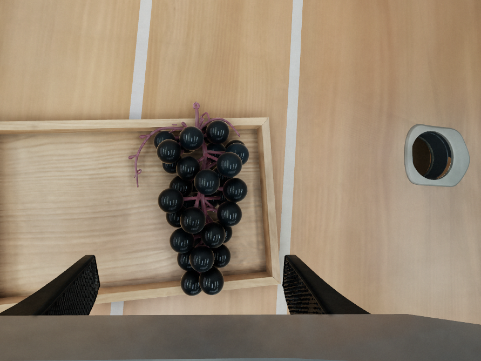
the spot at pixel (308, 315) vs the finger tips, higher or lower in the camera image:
Lower
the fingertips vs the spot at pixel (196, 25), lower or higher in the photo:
Lower
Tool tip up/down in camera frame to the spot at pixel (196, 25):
Up
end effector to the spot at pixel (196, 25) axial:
19.7 cm
